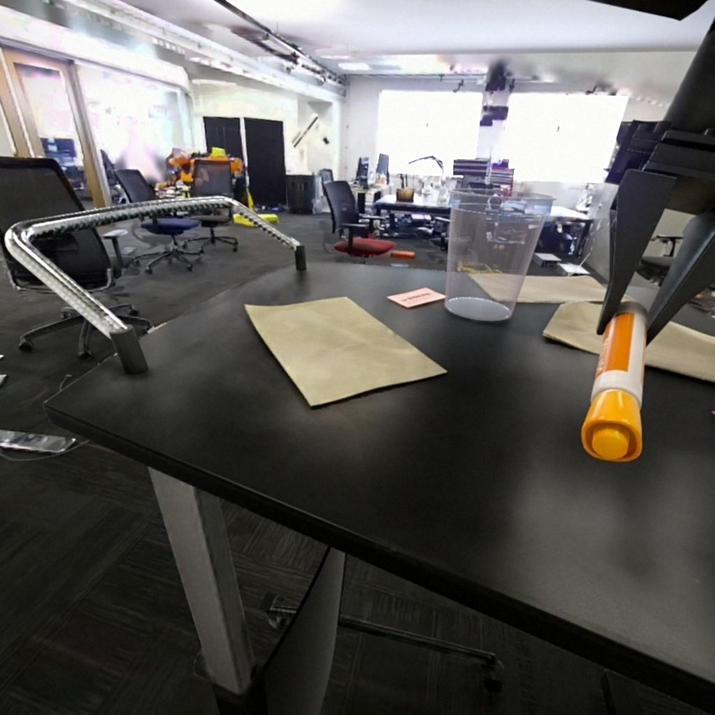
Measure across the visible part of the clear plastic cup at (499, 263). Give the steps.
Actual size ≈ 13.6 cm
Endpoints: (498, 323), (502, 190)
Size in the image = √((502 − 498)² + (323 − 190)²) = 133 px
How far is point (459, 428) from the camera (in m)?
0.218
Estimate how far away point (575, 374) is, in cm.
28.1
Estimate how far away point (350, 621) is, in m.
0.902
